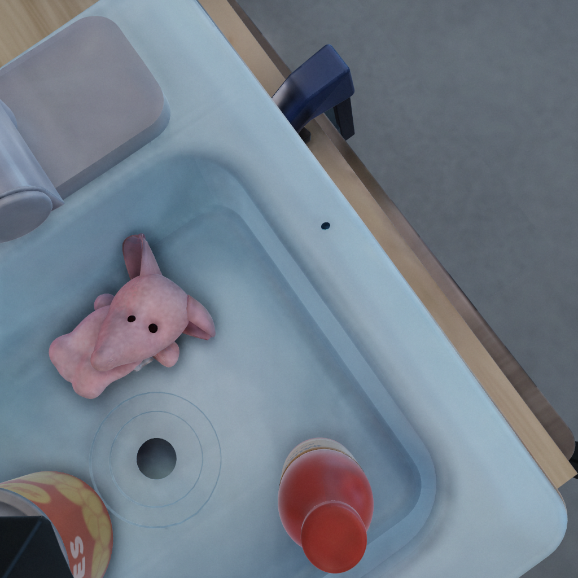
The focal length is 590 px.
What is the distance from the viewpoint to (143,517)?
0.857 feet

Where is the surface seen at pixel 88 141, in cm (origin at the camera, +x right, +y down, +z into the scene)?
(-7.4, -5.4, 21.6)

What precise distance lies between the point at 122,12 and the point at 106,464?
193 millimetres

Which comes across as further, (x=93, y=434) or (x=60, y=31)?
(x=93, y=434)

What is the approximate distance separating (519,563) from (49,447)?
7.86 inches

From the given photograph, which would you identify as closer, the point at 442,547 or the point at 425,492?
the point at 442,547

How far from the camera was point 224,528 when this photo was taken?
258 millimetres

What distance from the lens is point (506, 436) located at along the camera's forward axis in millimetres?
206

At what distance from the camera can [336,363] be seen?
0.869 feet

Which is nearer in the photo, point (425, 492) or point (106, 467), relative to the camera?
point (425, 492)

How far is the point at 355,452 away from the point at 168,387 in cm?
9.0

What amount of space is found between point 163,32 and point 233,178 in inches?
2.55

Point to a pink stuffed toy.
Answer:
[143, 334]

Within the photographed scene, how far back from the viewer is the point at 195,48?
232mm

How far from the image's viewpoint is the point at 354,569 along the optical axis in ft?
0.73

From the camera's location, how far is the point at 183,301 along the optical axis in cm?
25.3

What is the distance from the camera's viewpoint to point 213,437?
26.5 centimetres

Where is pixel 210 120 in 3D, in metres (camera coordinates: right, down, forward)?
(-0.031, -0.065, 0.227)
